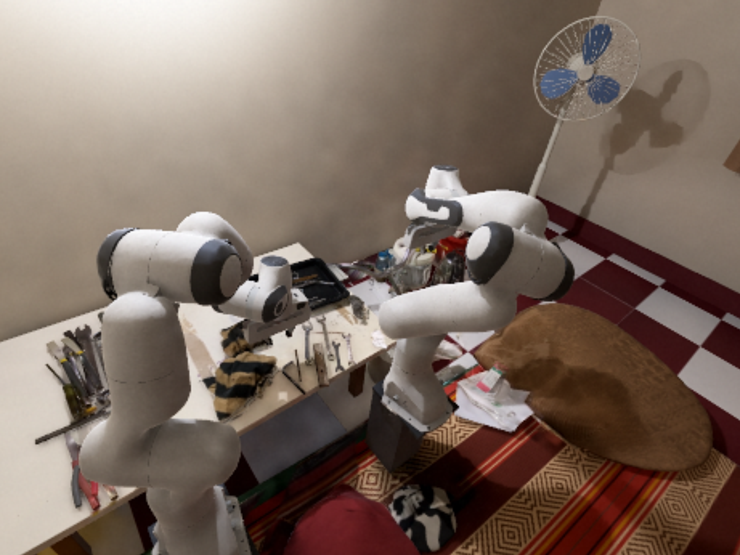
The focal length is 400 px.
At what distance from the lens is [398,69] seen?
1.660 m

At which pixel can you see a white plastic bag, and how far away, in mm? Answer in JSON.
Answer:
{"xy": [500, 403], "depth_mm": 1598}

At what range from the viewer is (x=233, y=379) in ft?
3.841

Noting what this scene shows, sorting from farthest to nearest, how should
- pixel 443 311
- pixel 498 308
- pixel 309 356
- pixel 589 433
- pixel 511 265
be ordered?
pixel 589 433, pixel 309 356, pixel 443 311, pixel 498 308, pixel 511 265

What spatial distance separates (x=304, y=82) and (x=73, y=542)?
60.72 inches

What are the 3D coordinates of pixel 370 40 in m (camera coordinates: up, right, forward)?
(0.890, 0.000, 1.504)

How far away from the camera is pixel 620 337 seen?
1918mm

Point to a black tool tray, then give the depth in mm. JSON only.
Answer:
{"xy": [334, 297], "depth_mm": 1534}

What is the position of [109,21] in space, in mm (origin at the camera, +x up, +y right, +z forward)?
(649, -658, 1014)

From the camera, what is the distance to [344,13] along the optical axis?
1.384 meters

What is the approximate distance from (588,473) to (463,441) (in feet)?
1.448

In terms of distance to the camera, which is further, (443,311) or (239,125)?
(239,125)

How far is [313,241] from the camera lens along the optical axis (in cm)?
189.1

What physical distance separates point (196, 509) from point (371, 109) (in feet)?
4.930

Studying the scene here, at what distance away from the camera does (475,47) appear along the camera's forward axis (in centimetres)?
186.8

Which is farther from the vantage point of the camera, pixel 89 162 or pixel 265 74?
pixel 265 74

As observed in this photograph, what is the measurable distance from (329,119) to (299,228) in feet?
1.581

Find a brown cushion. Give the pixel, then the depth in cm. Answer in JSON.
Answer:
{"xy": [554, 355], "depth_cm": 177.4}

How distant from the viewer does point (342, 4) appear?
4.470ft

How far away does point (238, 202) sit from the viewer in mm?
1528
